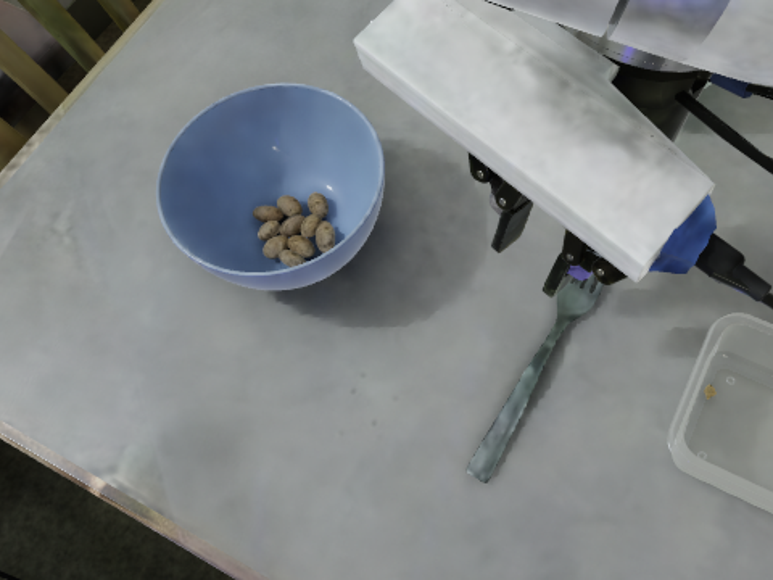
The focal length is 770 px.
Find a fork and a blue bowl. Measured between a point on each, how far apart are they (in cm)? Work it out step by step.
Fork: at (495, 443), depth: about 48.6 cm
Blue bowl: at (321, 153), depth: about 56.6 cm
Offset across the image: about 23.3 cm
Depth offset = 56.6 - 48.6 = 8.0 cm
Total distance = sqrt(offset across the image^2 + depth offset^2) = sqrt(23.3^2 + 8.0^2) = 24.6 cm
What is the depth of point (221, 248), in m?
0.541
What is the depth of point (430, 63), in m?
0.269
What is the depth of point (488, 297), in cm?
53.4
